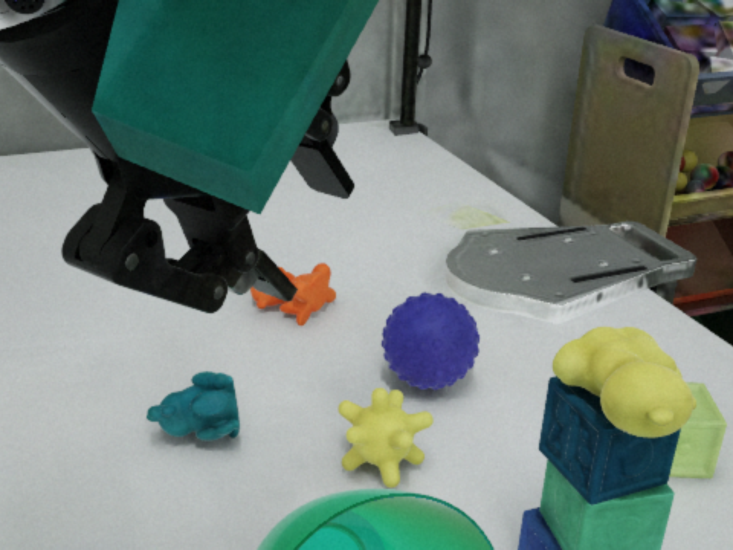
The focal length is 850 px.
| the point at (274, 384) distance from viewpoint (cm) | 76.2 |
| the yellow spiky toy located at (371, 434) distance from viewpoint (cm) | 63.2 |
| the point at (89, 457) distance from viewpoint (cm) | 66.4 |
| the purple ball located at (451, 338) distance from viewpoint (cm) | 71.4 |
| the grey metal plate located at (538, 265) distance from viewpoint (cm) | 94.2 |
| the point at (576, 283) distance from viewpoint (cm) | 90.5 |
